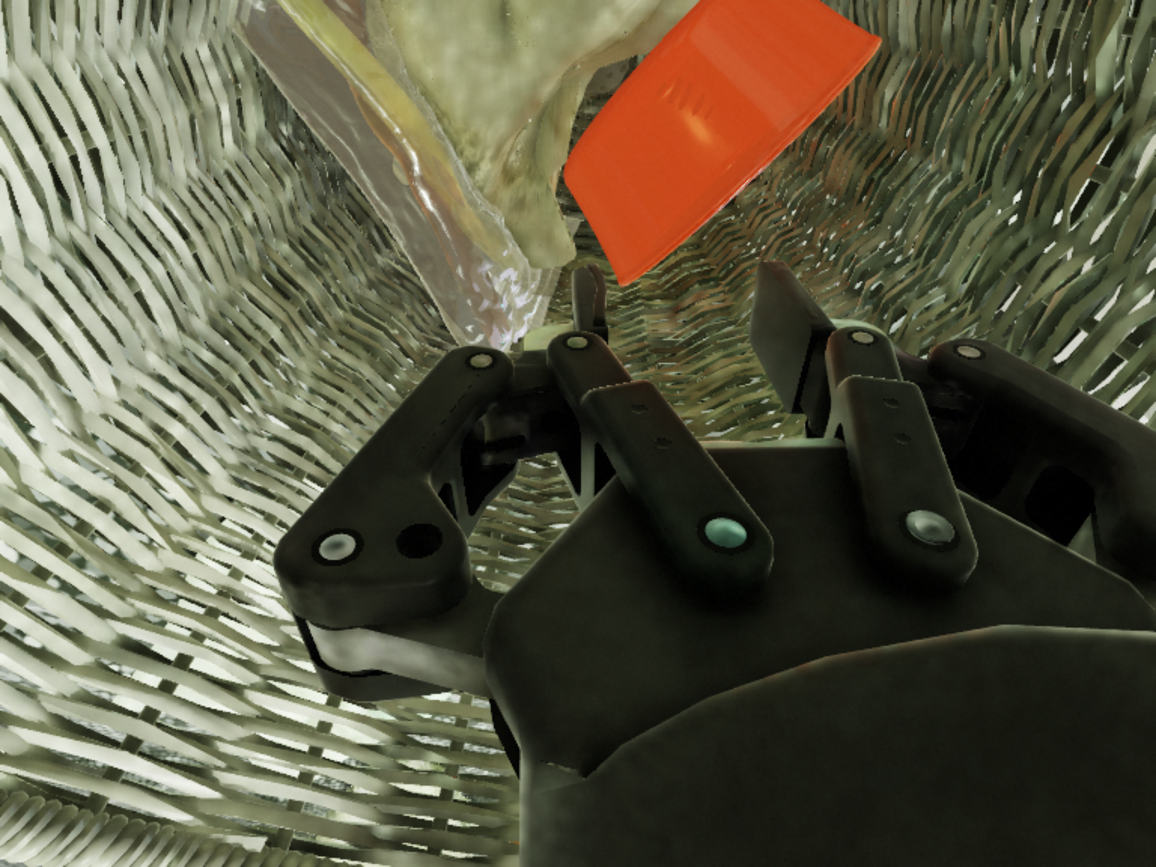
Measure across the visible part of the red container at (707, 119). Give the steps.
Physical size ≈ 4.8 cm
Endpoints: (645, 57), (759, 171)
Size in pixels = √((759 - 645)² + (171 - 57)²) = 161 px
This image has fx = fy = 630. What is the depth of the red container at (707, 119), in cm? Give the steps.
Distance from the camera = focal length × physical size / size in pixels = 630 × 4.8 / 161 = 18.8 cm
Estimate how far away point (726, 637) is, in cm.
7.1
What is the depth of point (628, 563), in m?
0.080
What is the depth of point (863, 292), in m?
0.214
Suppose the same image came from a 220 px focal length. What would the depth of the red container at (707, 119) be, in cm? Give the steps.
Distance from the camera = focal length × physical size / size in pixels = 220 × 4.8 / 161 = 6.6 cm
